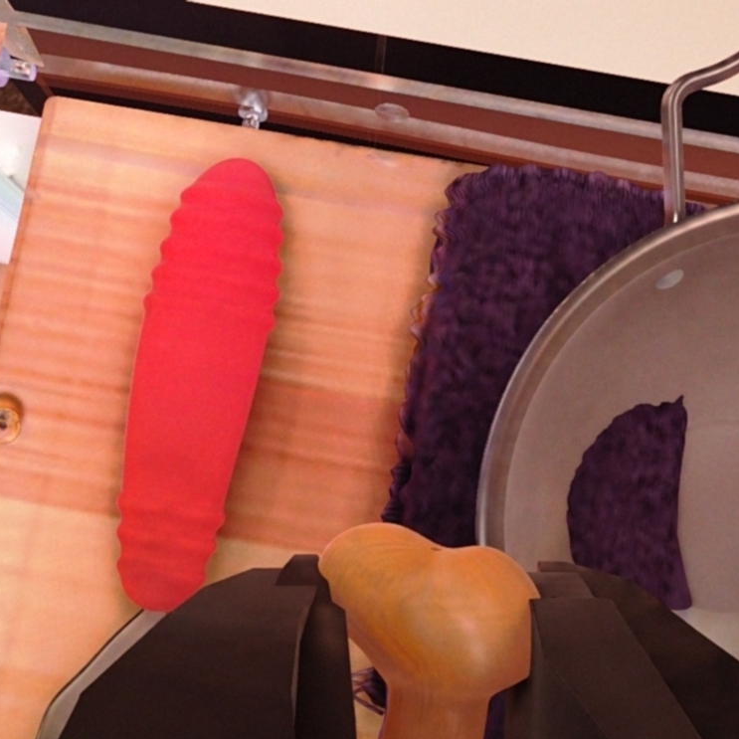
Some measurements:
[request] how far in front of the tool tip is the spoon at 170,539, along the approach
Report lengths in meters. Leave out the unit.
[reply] 0.059
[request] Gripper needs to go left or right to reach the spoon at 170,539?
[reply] left
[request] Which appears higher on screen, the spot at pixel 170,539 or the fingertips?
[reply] the spot at pixel 170,539
